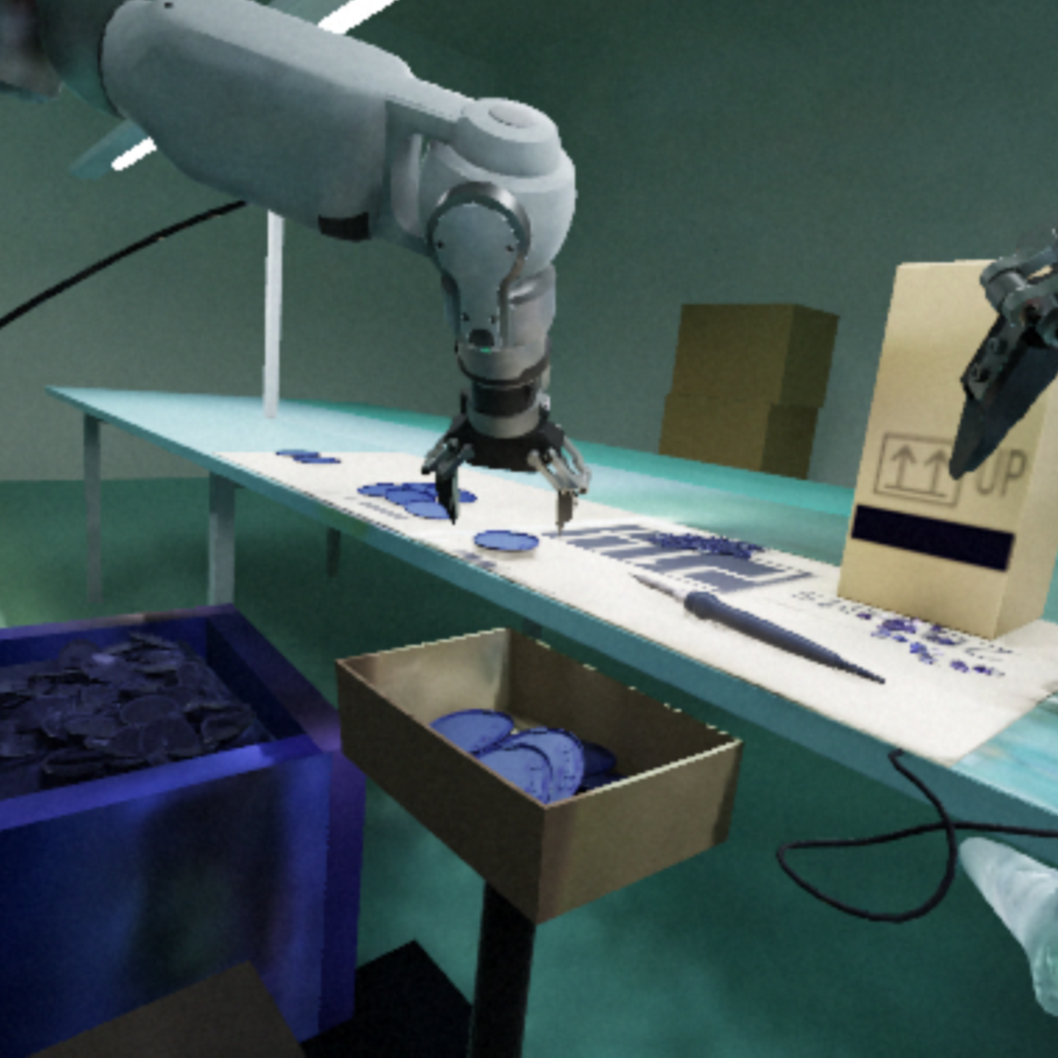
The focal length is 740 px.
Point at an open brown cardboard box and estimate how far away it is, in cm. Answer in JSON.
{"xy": [534, 875], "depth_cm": 38.5}
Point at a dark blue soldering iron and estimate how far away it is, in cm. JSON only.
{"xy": [710, 607], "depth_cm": 55.1}
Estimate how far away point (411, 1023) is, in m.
1.05
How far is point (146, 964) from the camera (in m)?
0.85
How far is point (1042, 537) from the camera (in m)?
0.60
